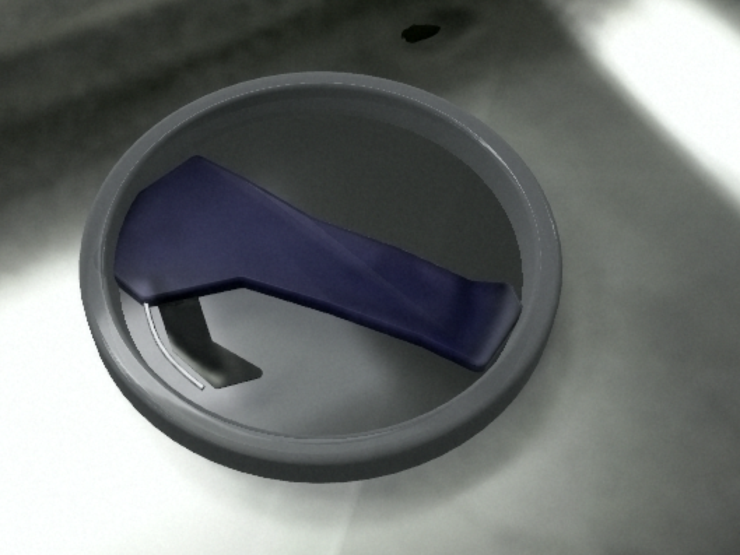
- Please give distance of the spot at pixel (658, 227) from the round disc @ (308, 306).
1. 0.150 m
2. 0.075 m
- 2
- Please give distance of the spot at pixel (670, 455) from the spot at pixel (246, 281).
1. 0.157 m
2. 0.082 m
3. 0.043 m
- 2
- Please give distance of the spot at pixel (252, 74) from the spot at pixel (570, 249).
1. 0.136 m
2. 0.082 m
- 2
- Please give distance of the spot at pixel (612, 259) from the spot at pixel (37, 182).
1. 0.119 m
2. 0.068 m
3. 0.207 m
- 1
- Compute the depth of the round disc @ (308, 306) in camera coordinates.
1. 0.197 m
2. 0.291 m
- 1
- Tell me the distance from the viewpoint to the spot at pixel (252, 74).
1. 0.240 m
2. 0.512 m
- 1
